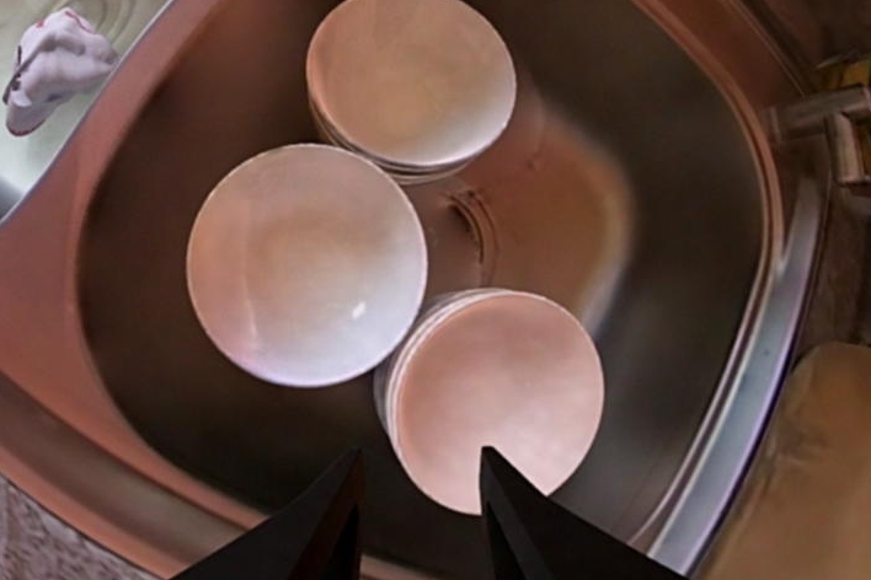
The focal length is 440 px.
My fingers need to get to the steel tap near [855, 111]. Left or right, up or down, forward or back, by how much each?
A. right by 0.257 m, up by 0.130 m and forward by 0.095 m B. left by 0.257 m, down by 0.130 m and forward by 0.095 m C. left by 0.257 m, up by 0.130 m and forward by 0.095 m D. right by 0.257 m, down by 0.130 m and forward by 0.095 m
Answer:
A.
Relative to my gripper, is the white bowl near [532, 398] on the left or the right?
A. right B. left
Answer:
A.
If the end effector travels 0.064 m straight along where it's pointed, does it stop short of the spot at [541, 375]?
A. Yes B. No
Answer:
A.
State the up/down offset of the steel double sink near [31, 323] from the gripper's pointing line in the gripper frame.
A. up by 0.027 m B. down by 0.027 m
Answer:
A.
The spot at [425, 103] — how much sideways and how much up or down to line up?
A. right by 0.004 m and up by 0.104 m B. right by 0.004 m and down by 0.104 m
Answer:
A.
What is the projected distance from the fingertips to the steel double sink near [31, 323] along the approach direction?
A. 0.032 m B. 0.019 m
Answer:
A.
